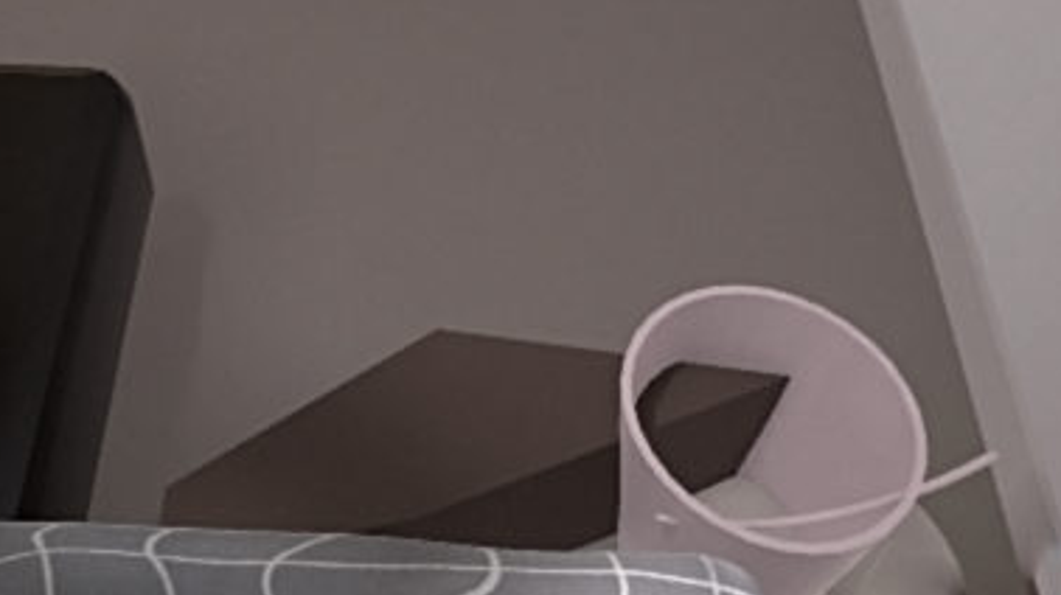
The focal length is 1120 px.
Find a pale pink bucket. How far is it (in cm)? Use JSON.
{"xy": [829, 416], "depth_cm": 97.6}
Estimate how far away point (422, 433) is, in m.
0.943
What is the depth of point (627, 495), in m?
0.954
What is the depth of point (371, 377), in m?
0.971
